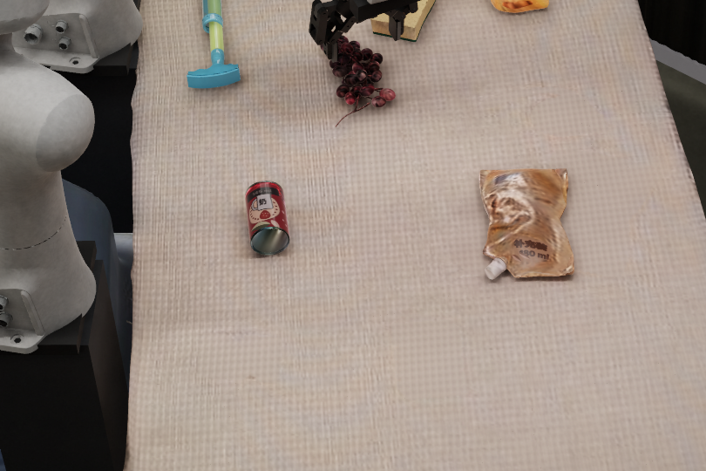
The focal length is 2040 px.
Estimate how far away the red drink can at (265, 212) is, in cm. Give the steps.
Actual size ≈ 9.7 cm
Endpoints: (262, 180), (271, 255)
Apparent size = √((271 - 262)² + (255 - 180)²) = 76 px
Depth = focal length · actual size / apparent size = 2040 · 9.7 / 76 = 260.4 cm
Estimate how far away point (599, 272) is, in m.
2.533
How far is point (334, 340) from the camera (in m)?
2.458
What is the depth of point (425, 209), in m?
2.616
